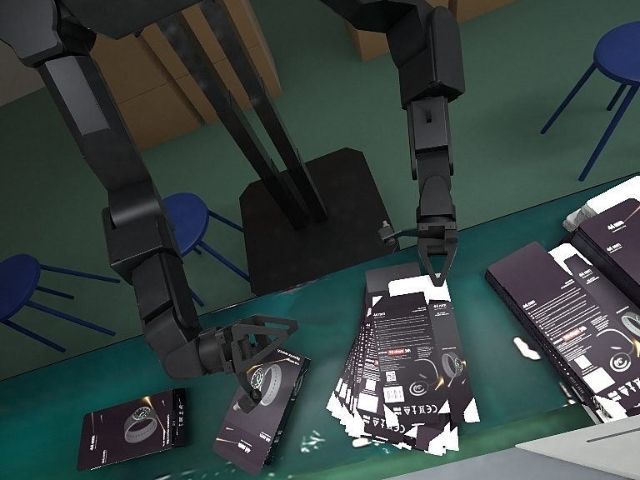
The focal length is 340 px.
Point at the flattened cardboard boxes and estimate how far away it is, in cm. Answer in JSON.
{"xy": [432, 376], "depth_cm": 55.5}
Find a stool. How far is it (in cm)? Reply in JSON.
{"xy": [187, 207], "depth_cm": 136.7}
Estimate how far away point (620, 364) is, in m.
0.496
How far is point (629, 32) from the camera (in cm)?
118.7
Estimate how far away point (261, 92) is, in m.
0.872
